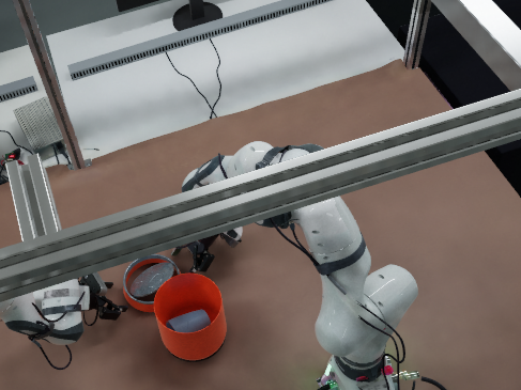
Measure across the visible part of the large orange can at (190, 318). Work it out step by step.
Real size ≈ 23.9 cm
Endpoints: (181, 273), (199, 360)
Size in pixels = √((199 − 181)² + (360 − 273)²) = 89 px
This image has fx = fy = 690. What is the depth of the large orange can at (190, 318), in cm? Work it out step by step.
Depth = focal length × real size / size in pixels = 690 × 23.9 / 89 = 185.3 cm
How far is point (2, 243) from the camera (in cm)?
219.5
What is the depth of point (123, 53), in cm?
261.4
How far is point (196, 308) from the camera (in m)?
1.969
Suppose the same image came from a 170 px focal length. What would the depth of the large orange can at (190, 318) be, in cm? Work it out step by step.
Depth = focal length × real size / size in pixels = 170 × 23.9 / 89 = 45.7 cm
